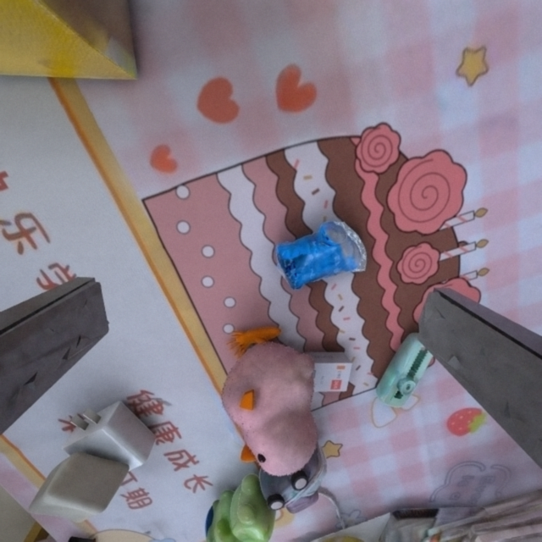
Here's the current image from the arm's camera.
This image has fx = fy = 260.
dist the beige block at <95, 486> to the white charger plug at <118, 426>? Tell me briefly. They're about 1.5 inches apart.
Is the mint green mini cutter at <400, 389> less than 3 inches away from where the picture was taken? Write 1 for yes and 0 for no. 0
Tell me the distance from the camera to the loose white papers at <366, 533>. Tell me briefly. Approximately 11.8 inches.
